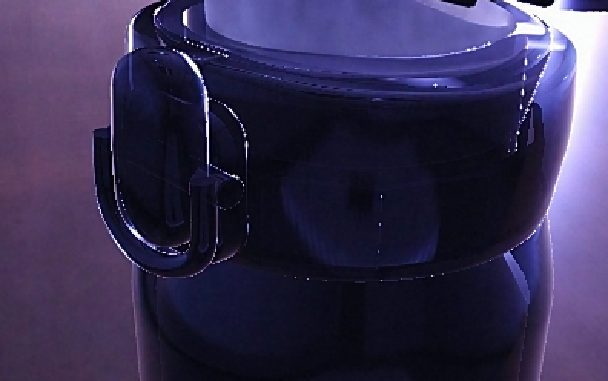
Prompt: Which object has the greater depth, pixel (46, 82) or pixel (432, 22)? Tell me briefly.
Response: Comparing how far pixel (46, 82) and pixel (432, 22) are from the camera, the farther is pixel (46, 82).

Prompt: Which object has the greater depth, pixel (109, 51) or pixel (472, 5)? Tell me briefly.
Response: Comparing how far pixel (109, 51) and pixel (472, 5) are from the camera, the farther is pixel (109, 51).

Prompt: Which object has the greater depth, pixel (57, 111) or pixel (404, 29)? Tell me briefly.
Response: Comparing how far pixel (57, 111) and pixel (404, 29) are from the camera, the farther is pixel (57, 111).

